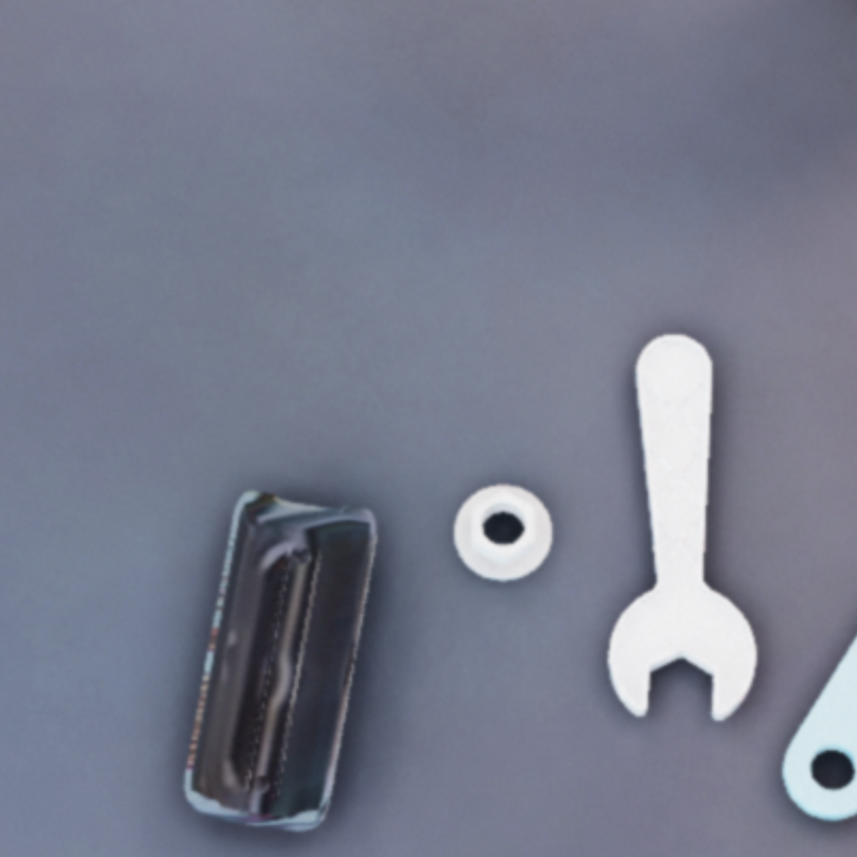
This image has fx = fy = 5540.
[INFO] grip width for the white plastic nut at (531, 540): 0.03m
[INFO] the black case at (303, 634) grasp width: 0.05m
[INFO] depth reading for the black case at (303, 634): 1.84m
